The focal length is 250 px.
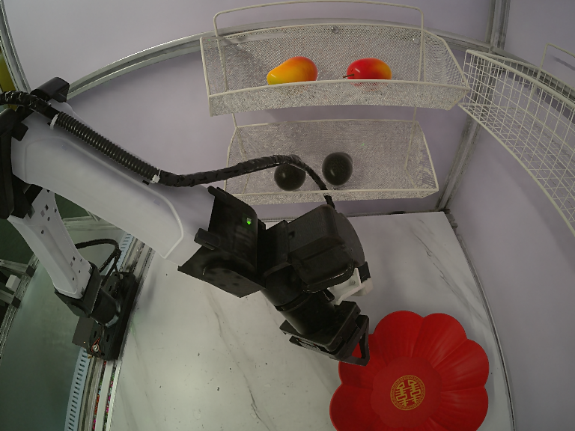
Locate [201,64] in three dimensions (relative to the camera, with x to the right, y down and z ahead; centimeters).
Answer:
(-14.7, -25.7, 35.5)

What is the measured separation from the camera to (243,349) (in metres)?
0.37

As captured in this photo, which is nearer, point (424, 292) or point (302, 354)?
point (302, 354)

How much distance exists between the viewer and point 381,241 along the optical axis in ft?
1.62

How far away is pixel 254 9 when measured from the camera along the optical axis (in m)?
0.29

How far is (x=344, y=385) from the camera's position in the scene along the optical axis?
278 mm

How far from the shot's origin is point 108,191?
0.15m

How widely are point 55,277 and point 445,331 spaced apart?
0.60 meters

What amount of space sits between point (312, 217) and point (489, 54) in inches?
11.64

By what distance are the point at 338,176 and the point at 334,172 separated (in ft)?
0.03

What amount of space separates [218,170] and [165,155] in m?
0.38

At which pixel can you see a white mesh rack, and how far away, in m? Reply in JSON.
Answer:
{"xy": [338, 95], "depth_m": 0.262}

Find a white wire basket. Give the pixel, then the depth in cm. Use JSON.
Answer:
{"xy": [505, 146], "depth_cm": 17.6}

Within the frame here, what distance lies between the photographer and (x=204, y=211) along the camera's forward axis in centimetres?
19.9

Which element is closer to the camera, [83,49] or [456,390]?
[456,390]

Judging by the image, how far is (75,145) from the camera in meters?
0.13

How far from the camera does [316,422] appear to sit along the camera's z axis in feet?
0.91

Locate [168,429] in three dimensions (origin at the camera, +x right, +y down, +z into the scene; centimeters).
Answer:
(-19.3, 34.8, 26.7)
